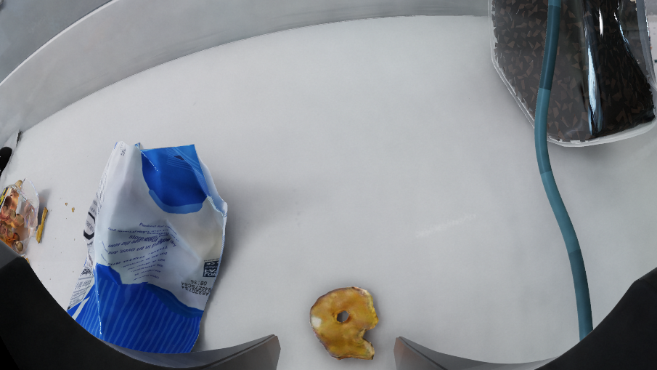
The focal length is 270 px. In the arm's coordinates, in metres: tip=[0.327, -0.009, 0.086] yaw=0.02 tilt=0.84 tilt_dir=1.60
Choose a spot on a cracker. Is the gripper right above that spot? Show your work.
Cracker: at (332, 304)
Going straight down, the gripper lands at: (338, 340)
Error right in the picture: about -0.004 m
Error up in the picture: about 0.021 m
Picture right, in the arm's axes = (cos(yaw), sin(yaw)) = (cos(0.02), sin(0.02)) = (1.000, 0.020)
Picture up, in the arm's axes = (-sin(yaw), cos(yaw)) = (-0.020, 1.000)
Move = error right * picture right + error up * picture up = -0.004 * (1.000, 0.020) + 0.021 * (-0.020, 1.000) = (-0.004, 0.021) m
New position = tip + move = (0.327, -0.009) + (-0.004, 0.021) = (0.323, 0.012) m
Length of the move = sqrt((-0.004)^2 + 0.021^2) = 0.021 m
Lined up (within 0.02 m)? 0.021 >= 0.02, so no
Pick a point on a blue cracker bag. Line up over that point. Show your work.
Blue cracker bag: at (172, 221)
Going straight down, the gripper lands at: (338, 340)
Error right in the picture: about -0.094 m
Error up in the picture: about 0.054 m
Picture right, in the arm's axes = (cos(yaw), sin(yaw)) = (cos(0.02), sin(0.02)) = (1.000, 0.020)
Picture up, in the arm's axes = (-sin(yaw), cos(yaw)) = (-0.020, 1.000)
Move = error right * picture right + error up * picture up = -0.094 * (1.000, 0.020) + 0.054 * (-0.020, 1.000) = (-0.095, 0.052) m
New position = tip + move = (0.327, -0.009) + (-0.095, 0.052) = (0.232, 0.043) m
Length of the move = sqrt((-0.095)^2 + 0.052^2) = 0.108 m
Lined up already (within 0.02 m)? 0.108 >= 0.02, so no
